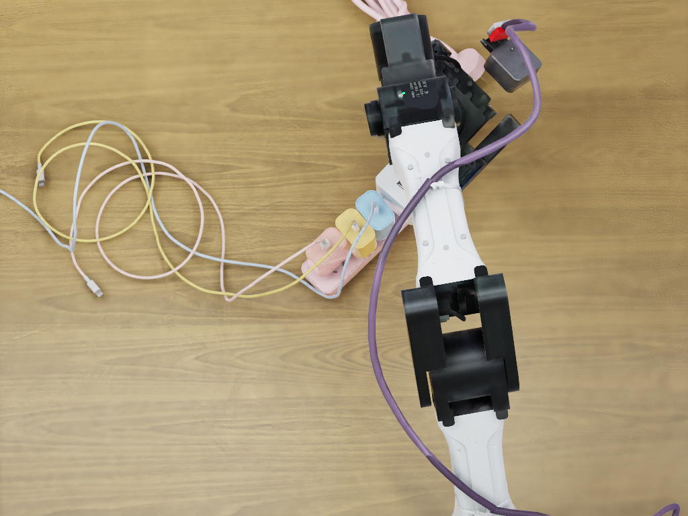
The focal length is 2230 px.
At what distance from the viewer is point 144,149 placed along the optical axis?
2408mm

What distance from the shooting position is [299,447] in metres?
2.331

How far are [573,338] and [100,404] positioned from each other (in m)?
0.504

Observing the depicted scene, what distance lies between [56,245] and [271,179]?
0.243 meters

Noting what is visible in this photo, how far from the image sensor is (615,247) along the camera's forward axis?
2.368 m

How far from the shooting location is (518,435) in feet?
7.617

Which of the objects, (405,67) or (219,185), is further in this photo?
(219,185)

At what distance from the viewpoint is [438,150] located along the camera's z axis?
202.3 cm

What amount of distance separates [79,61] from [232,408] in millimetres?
428

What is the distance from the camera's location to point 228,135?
2424 mm

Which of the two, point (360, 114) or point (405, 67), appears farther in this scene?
point (360, 114)

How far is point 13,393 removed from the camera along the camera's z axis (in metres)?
2.363

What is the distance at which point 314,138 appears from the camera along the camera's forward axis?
2.418 meters

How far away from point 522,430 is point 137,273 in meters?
0.444

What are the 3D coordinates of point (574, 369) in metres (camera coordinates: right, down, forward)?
(0.242, 0.117, 2.336)

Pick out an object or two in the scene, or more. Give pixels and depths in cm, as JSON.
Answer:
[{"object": "pink usb cable", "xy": [149, 277], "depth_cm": 237.2}, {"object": "blue usb cable", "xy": [10, 197], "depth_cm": 241.6}, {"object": "yellow usb cable", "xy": [118, 233], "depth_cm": 239.6}]

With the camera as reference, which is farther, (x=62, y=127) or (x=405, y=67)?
(x=62, y=127)

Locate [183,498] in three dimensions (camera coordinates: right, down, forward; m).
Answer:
(-0.168, 0.251, 2.324)
